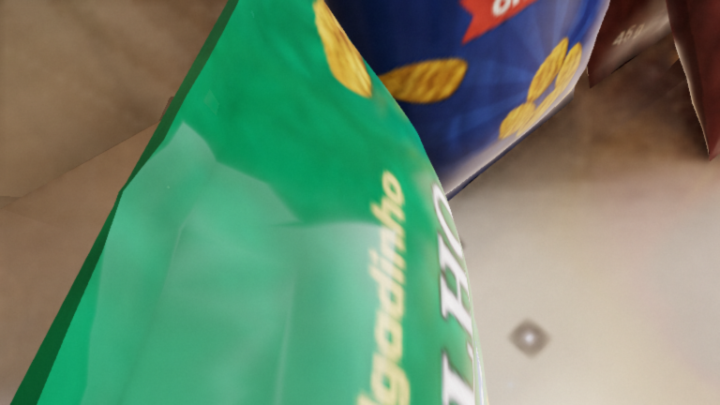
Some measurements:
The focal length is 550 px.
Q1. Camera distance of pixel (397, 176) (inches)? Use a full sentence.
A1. Pixel (397, 176) sits 4 inches from the camera.

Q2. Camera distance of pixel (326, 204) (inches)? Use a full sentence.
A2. From the viewpoint of this photo, pixel (326, 204) is 3 inches away.

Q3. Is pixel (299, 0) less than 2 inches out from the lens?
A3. No.

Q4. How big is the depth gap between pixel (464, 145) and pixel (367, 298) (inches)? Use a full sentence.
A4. With pixel (367, 298) set to zero depth, pixel (464, 145) sits at 6 inches.

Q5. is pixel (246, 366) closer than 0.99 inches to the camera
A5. No.

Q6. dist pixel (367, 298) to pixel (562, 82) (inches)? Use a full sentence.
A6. The distance of pixel (367, 298) from pixel (562, 82) is about 8 inches.

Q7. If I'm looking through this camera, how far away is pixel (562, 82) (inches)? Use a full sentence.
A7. The depth of pixel (562, 82) is 10 inches.

